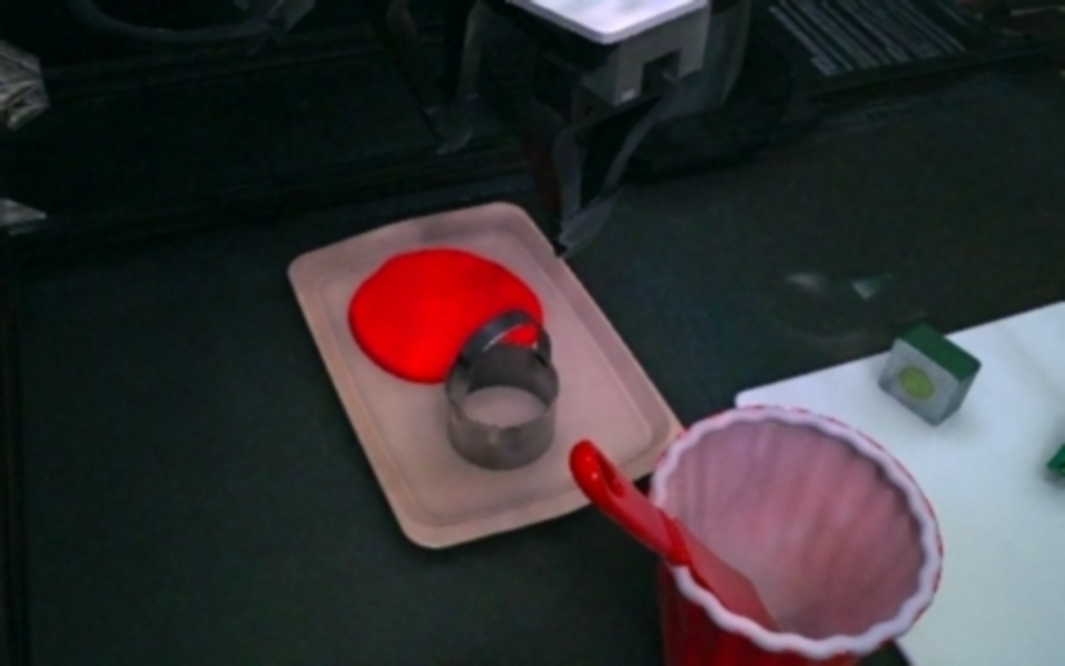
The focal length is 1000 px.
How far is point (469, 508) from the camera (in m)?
0.472
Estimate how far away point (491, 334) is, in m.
0.452
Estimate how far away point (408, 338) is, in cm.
53.7
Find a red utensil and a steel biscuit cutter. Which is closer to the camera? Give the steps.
Red utensil: pixel (647, 531), depth ≈ 30.6 cm
Steel biscuit cutter: pixel (521, 361), depth ≈ 50.8 cm
Depths: 30.6 < 50.8
Closer: red utensil
